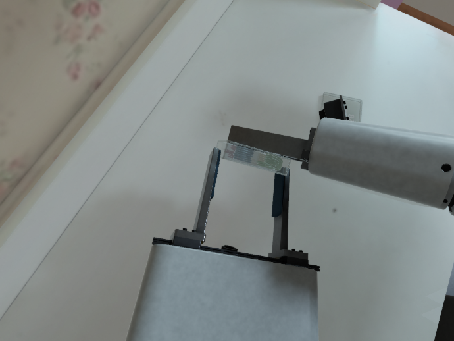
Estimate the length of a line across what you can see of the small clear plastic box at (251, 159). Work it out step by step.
Real size ≈ 1.9 cm
Edge pixels: (250, 166), (255, 148)
Size in pixels = √((255 - 250)² + (166 - 148)²) = 19 px
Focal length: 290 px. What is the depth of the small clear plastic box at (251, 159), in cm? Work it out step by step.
Distance from the camera = focal length · real size / size in pixels = 290 · 1.9 / 19 = 29.0 cm
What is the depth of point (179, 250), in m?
0.231
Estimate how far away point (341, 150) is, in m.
0.197
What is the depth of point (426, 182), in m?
0.175
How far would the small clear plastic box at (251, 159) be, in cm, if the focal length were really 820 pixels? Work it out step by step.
Distance from the camera = focal length · real size / size in pixels = 820 · 1.9 / 19 = 82.0 cm
